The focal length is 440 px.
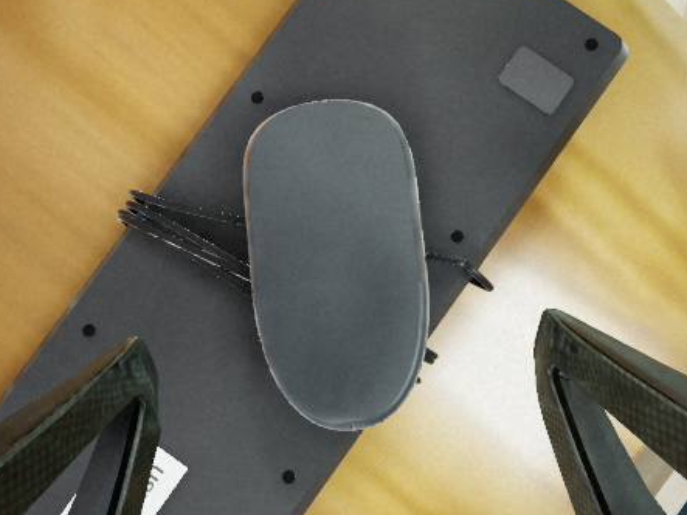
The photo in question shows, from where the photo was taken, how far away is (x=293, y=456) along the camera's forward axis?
0.171 metres

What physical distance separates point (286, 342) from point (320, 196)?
0.048 metres

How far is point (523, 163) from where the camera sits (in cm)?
17.3

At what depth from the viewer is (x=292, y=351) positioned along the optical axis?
0.450 ft

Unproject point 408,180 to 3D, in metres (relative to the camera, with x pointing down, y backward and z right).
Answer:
(-0.025, -0.143, 0.021)

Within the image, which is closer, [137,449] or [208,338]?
[137,449]

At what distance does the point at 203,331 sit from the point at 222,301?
0.014m

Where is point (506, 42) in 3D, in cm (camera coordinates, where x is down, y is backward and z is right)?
(-8.7, -17.5, 6.6)

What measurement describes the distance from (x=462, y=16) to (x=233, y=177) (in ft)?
0.374

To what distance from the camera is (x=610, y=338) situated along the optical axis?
0.081m

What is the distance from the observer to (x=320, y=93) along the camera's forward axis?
0.176 m

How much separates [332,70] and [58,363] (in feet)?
0.528

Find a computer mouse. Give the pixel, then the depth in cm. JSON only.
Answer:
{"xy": [360, 221], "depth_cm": 14.1}

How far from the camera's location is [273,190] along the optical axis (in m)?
0.144

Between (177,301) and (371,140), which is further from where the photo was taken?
(177,301)

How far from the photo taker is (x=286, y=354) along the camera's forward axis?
5.40 inches

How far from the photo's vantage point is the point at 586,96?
17.3cm
